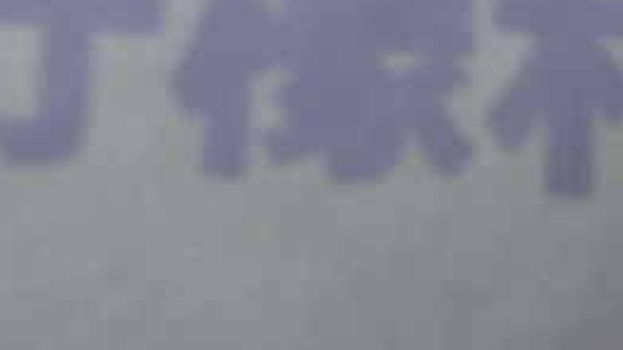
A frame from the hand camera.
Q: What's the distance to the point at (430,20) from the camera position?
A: Approximately 11.0cm
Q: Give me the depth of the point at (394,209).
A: Approximately 10.8cm
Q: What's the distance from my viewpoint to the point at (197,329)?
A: Approximately 10.6cm
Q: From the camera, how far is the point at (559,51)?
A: Approximately 11.1cm
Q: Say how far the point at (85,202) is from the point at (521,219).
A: Approximately 2.7cm
